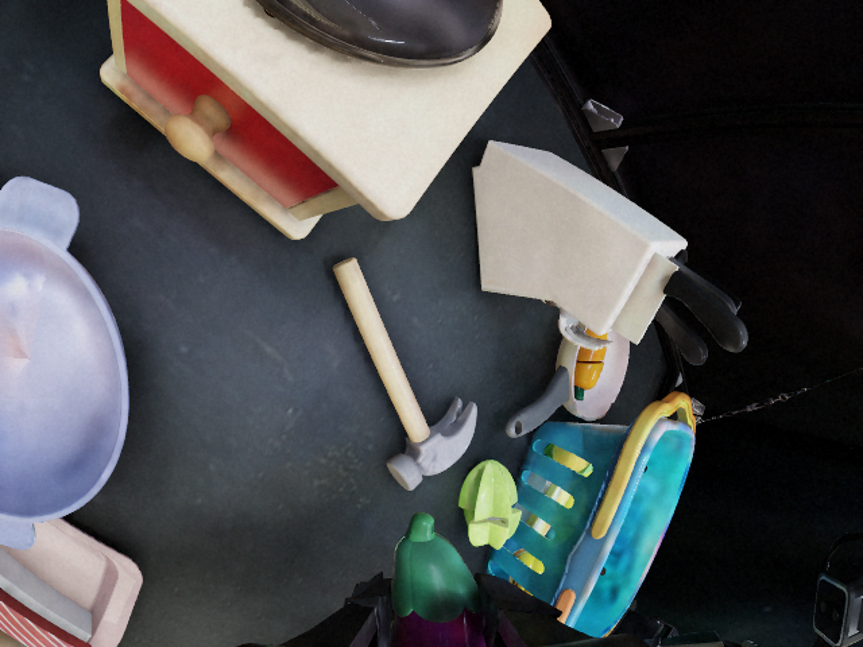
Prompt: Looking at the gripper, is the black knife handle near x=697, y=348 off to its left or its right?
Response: right

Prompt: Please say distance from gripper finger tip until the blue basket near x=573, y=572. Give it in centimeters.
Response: 19

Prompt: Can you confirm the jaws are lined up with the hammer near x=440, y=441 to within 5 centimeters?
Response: yes

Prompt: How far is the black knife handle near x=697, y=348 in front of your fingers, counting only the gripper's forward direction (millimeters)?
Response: 90

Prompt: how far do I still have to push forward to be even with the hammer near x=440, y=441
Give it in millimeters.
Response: 139

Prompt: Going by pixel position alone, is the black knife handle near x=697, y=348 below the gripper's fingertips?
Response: no

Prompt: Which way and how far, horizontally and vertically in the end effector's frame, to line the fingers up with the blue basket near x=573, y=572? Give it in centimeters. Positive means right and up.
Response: (10, -8)

